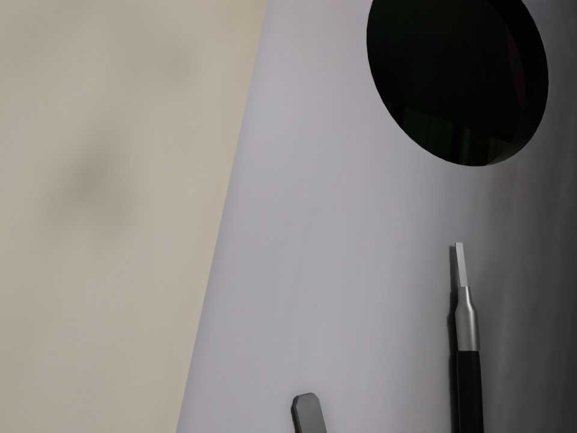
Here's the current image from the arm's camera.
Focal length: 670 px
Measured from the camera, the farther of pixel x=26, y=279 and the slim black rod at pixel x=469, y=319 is the slim black rod at pixel x=469, y=319.
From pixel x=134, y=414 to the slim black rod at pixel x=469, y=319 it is thirteen centimetres.
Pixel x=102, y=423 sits thirteen centimetres from the camera.
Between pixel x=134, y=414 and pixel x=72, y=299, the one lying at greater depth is pixel x=134, y=414.
